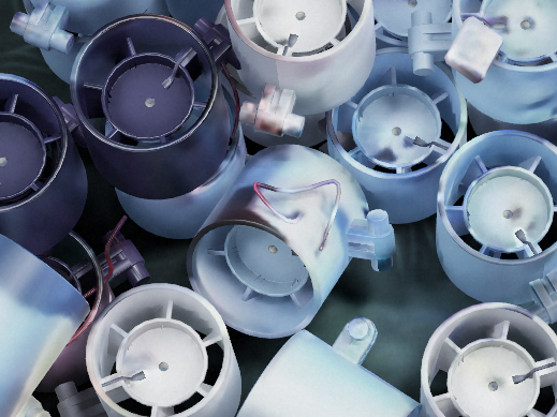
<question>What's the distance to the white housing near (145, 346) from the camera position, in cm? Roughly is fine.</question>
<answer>99 cm.</answer>
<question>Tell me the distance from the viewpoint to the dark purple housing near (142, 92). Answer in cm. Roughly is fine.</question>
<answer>96 cm.</answer>
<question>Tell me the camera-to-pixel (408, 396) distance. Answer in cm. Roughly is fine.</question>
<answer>101 cm.</answer>
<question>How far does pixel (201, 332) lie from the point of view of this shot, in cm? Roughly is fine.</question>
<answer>102 cm.</answer>
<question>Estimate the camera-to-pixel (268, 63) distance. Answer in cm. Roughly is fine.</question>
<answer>94 cm.</answer>
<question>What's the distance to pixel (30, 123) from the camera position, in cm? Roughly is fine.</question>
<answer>95 cm.</answer>
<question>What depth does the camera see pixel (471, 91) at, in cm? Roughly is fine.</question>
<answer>97 cm.</answer>
